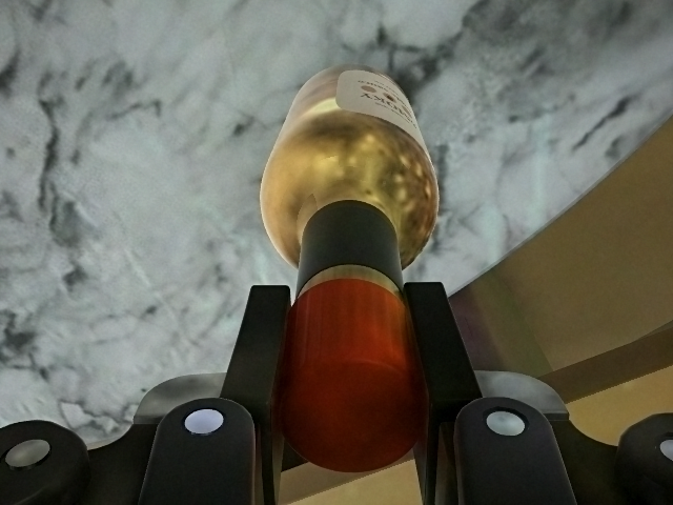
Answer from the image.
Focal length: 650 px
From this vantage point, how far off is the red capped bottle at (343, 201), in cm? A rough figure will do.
15 cm.

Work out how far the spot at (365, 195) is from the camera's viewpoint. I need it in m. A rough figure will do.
0.15 m.

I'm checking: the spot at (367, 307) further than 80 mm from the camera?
Yep.

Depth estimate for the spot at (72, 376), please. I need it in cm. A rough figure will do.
35 cm.

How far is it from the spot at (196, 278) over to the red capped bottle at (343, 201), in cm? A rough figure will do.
19 cm.

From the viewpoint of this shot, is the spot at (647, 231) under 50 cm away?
Nope.

